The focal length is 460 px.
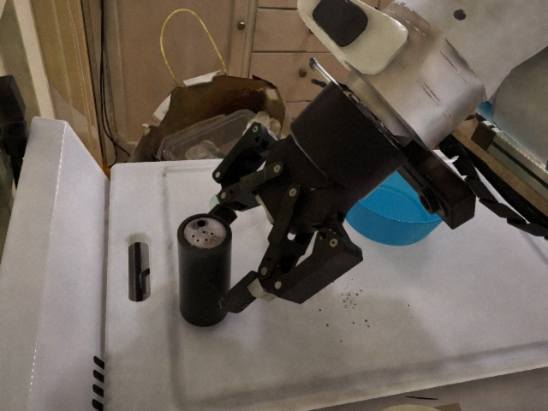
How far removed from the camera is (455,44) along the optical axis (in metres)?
0.258

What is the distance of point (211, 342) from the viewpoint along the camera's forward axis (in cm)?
36.3

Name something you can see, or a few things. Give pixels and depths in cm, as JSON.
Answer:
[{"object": "black cylinder shaker", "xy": [201, 300], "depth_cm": 34.5}]

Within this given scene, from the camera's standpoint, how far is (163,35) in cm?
157.7

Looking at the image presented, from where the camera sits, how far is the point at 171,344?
35.9 centimetres

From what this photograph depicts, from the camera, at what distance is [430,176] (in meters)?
0.328

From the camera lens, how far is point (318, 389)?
1.141ft

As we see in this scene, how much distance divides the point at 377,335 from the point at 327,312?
0.147 feet

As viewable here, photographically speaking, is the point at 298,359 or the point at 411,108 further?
the point at 298,359

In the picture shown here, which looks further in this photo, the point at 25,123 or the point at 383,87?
the point at 25,123

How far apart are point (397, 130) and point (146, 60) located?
1.506 metres

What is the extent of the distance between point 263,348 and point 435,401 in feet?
0.524

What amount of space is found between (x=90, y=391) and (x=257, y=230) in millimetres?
203

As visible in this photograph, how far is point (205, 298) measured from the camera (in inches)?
13.48

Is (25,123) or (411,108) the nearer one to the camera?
(411,108)

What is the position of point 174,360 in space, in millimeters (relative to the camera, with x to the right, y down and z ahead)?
(-76, 118, 350)

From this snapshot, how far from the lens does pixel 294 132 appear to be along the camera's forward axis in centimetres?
30.4

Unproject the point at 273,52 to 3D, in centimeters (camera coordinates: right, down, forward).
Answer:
(-0.2, -57.4, 173.1)
